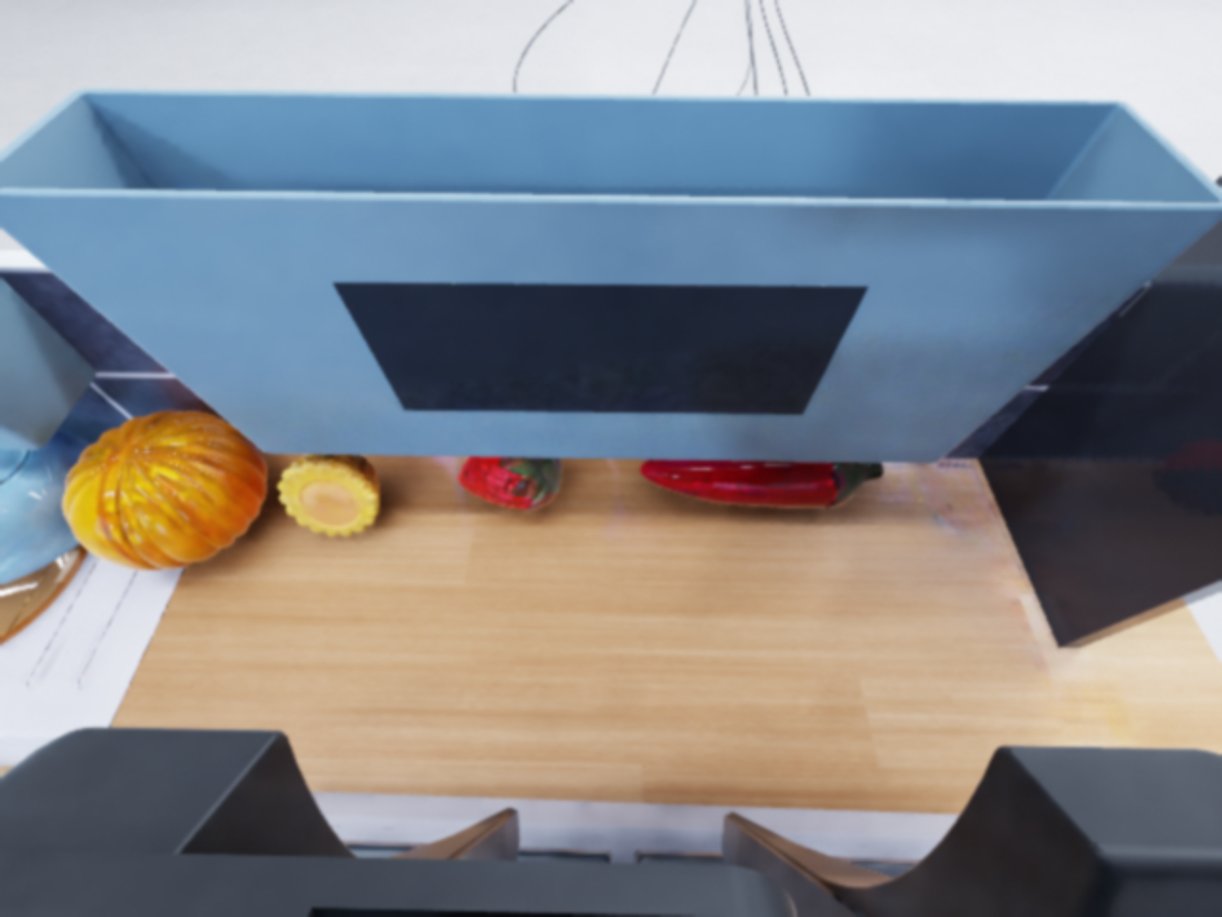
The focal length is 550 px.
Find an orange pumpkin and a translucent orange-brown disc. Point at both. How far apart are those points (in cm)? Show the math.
Orange pumpkin: pixel (209, 484), depth ≈ 20.5 cm
Translucent orange-brown disc: pixel (35, 595), depth ≈ 21.2 cm
Gap across the image ≈ 8.4 cm
Depth gap = 21.2 - 20.5 = 0.7 cm
Total distance = sqrt(gap across the image^2 + depth gap^2) = sqrt(8.4^2 + 0.7^2) = 8.4 cm
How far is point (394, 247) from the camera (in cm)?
11.7
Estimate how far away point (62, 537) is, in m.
0.217
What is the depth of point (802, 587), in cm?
22.2
